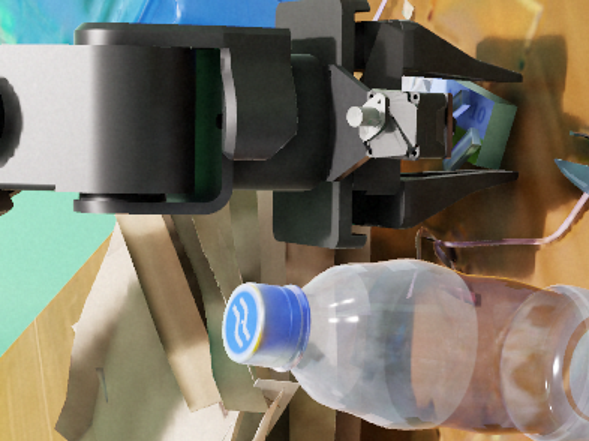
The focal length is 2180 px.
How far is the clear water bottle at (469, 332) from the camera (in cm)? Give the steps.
Actual size ≈ 6.0 cm
Edges: (457, 430), (476, 276)
Apparent size = sqrt((476 - 457)^2 + (430 - 276)^2) = 155 px
Depth = focal length * actual size / apparent size = 2180 * 6.0 / 155 = 84.4 cm
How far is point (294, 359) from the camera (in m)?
0.799
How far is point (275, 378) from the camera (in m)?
1.009
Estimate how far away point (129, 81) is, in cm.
84.1
